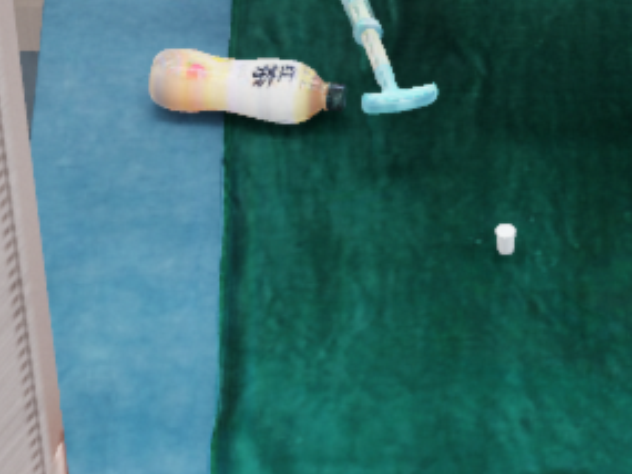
Query: Any idea how far the drink bottle at pixel (200, 85) is from the spot at (202, 102)?
Result: 0.02 metres
Query: The spot at (165, 100) — depth?
A) 4.21 metres
B) 2.11 metres
Result: A
Query: Along the viewing direction, how far away is the spot at (202, 102)?
A) 2.71 metres
B) 4.20 metres
Result: B
Query: What depth would a depth sensor at the camera report for the drink bottle at pixel (200, 85)?
A) 4.19 metres
B) 2.75 metres
Result: A
